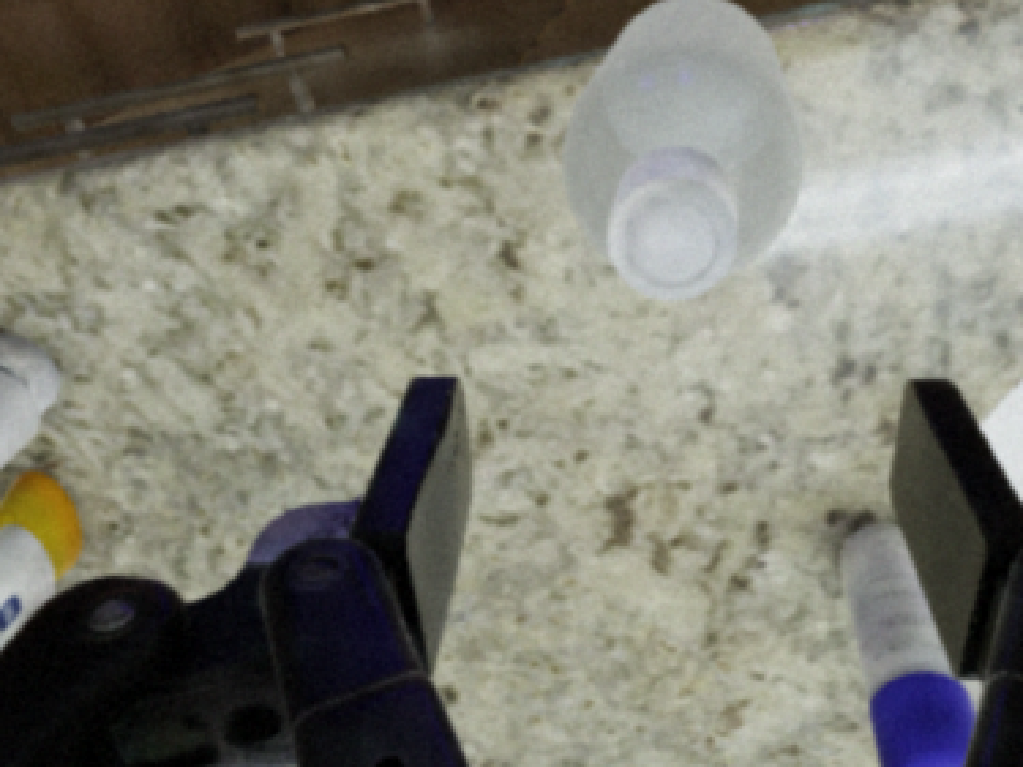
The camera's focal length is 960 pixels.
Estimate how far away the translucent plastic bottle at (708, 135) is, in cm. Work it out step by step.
True size ~ 5.5 cm
Opposite edges: (570, 118), (804, 147)
Size in pixels = sqrt((804 - 570)**2 + (147 - 118)**2) = 236 px
Depth = focal length * true size / size in pixels = 960 * 5.5 / 236 = 22.4 cm
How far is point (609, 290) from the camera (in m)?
0.369
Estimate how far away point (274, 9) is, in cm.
115.9
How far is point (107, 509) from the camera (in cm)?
42.7
